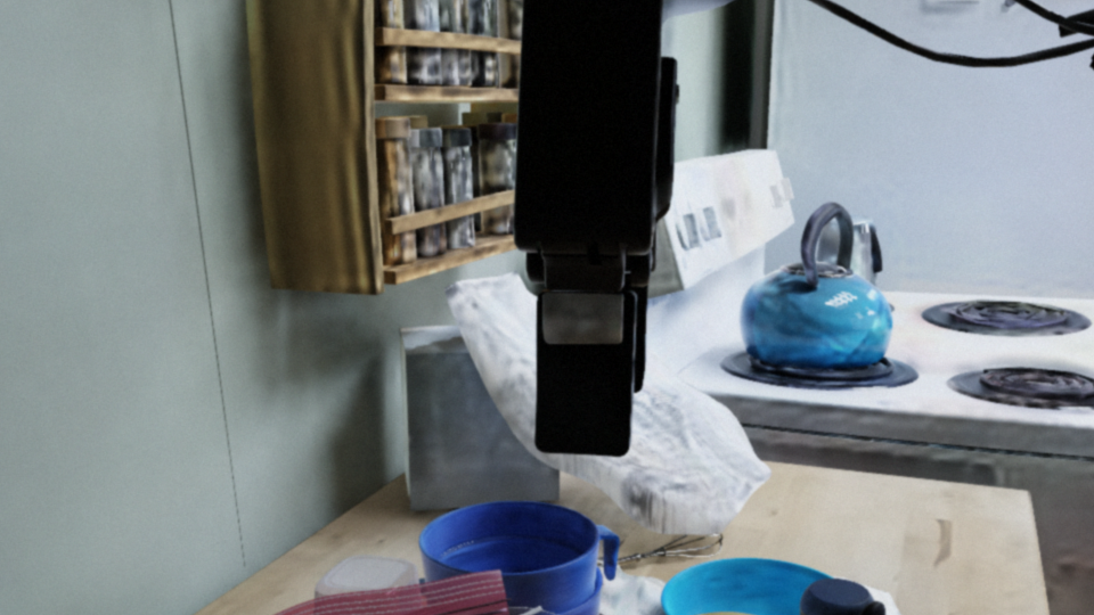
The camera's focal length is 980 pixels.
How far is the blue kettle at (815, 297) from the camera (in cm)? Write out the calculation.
Real span: about 16.4 cm
Opposite edges: (739, 331), (861, 277)
Apparent span = sqrt((861 - 739)^2 + (331 - 277)^2) = 133 px
Distance from the camera = focal length * real span / apparent span = 980 * 16.4 / 133 = 120.8 cm
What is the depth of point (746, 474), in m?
0.754
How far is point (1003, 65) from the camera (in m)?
0.385
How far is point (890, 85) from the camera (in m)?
1.862
